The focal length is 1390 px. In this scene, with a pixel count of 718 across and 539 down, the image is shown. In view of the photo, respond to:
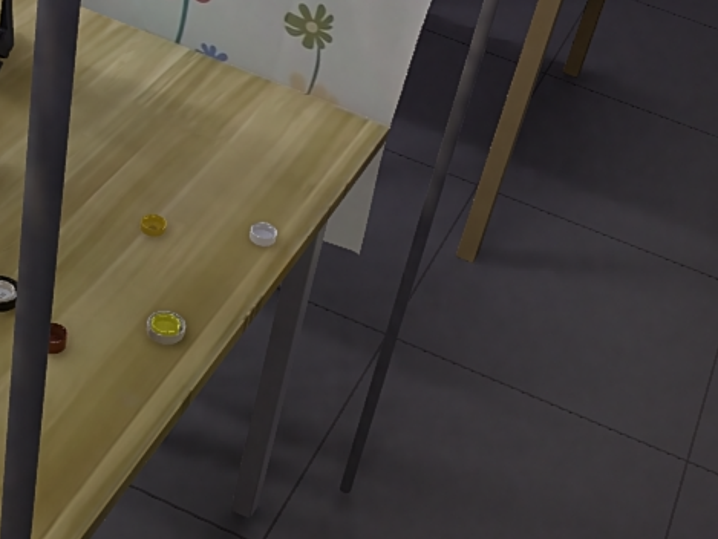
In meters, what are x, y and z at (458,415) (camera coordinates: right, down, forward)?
(0.181, 0.267, 2.546)

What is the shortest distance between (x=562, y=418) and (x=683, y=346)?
1.275 ft

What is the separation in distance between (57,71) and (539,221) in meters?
2.524

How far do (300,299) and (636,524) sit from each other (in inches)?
32.81

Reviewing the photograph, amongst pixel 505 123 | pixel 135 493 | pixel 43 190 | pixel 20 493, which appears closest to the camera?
pixel 43 190

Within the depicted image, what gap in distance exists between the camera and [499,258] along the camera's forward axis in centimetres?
294.6

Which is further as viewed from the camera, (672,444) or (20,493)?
(672,444)

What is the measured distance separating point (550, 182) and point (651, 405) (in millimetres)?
709

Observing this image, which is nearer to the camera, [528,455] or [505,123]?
[528,455]

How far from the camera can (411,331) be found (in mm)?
2701

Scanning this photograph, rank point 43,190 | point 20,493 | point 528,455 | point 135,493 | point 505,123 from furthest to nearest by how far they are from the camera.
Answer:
point 505,123
point 528,455
point 135,493
point 20,493
point 43,190

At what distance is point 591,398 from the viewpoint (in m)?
2.660

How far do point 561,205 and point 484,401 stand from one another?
0.714 m

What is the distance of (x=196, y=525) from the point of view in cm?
221.9

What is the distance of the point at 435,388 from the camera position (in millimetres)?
2591

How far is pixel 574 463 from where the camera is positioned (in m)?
2.515

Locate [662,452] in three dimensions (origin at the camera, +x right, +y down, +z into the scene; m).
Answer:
(0.557, 0.337, 2.586)

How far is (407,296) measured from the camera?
2.071m

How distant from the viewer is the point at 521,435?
2.541 meters

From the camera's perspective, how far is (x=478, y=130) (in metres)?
3.322

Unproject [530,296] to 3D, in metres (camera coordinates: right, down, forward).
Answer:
(0.351, 0.055, 2.866)

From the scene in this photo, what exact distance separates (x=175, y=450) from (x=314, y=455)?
0.792 feet

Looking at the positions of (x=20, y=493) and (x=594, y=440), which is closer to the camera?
(x=20, y=493)
